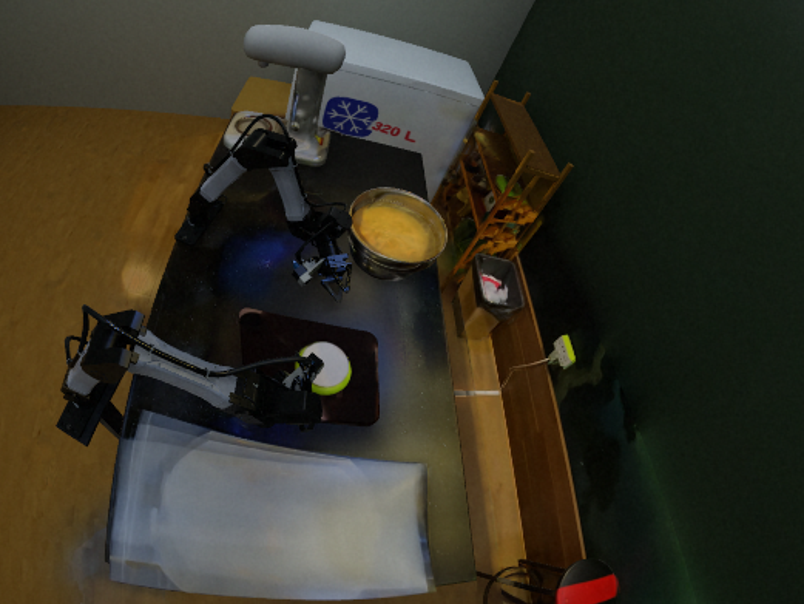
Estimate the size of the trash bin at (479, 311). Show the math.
Physical span ≈ 49.6 cm
Opposite edges: (470, 338), (509, 261)
Span in pixels = √((509 - 470)² + (338 - 261)²) = 86 px
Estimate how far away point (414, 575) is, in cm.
70.6
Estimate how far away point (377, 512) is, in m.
0.789
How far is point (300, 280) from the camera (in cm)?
102.8
